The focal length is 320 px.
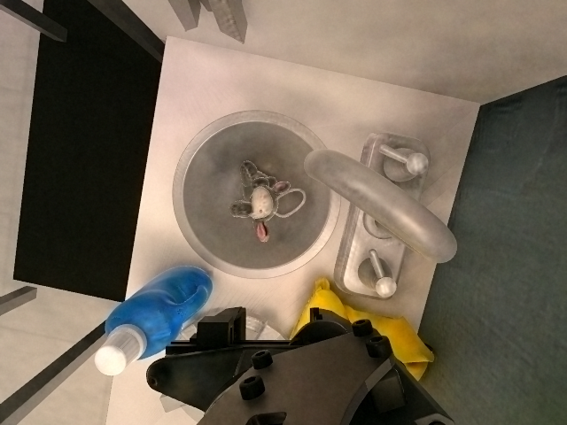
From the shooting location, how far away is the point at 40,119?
0.795m

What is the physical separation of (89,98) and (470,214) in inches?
33.89

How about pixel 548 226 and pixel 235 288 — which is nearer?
pixel 548 226

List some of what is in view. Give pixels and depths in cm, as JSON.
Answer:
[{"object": "spout", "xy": [361, 186], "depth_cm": 14.9}, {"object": "plush toy", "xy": [260, 191], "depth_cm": 31.3}, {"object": "blue detergent bottle", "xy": [159, 297], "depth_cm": 23.9}, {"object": "tap handle", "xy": [382, 274], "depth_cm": 25.8}]

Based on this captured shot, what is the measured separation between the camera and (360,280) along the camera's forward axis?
295mm

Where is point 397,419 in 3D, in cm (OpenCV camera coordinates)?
(1.9, 3.4, 5.3)

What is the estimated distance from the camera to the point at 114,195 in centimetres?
81.4

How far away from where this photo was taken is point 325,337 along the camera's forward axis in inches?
5.30

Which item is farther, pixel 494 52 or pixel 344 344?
pixel 494 52

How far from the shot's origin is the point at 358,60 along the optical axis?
25.7 cm

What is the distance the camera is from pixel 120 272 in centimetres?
83.9

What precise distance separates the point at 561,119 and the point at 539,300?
0.115 m

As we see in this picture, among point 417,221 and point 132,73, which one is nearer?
point 417,221

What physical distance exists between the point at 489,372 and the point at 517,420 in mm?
33

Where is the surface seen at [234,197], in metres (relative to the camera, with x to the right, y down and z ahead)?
(-0.056, -0.018, 0.366)

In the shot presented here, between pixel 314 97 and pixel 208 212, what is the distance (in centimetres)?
16.0

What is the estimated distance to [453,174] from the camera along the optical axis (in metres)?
0.304

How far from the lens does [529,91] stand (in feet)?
0.784
